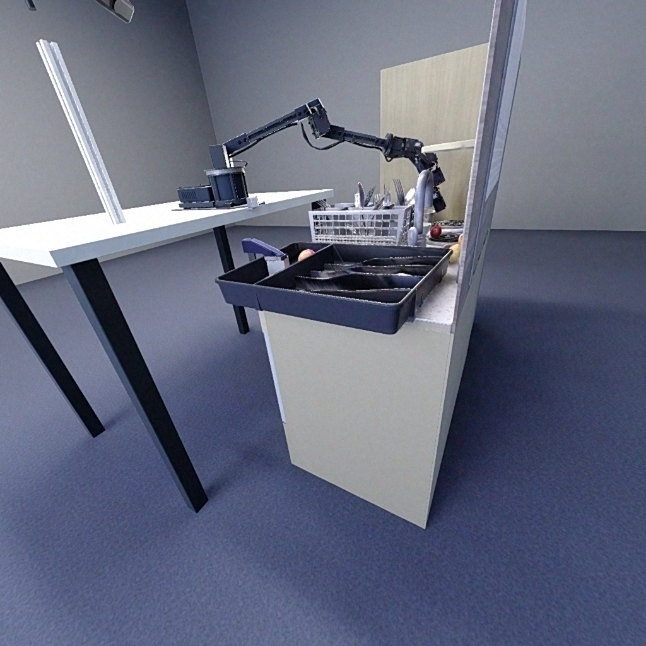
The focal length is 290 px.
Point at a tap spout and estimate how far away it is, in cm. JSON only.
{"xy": [426, 199], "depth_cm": 69.8}
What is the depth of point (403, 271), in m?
0.532
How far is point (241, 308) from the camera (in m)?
1.545
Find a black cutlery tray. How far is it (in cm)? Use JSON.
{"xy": [363, 291], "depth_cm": 46.2}
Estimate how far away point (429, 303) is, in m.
0.494
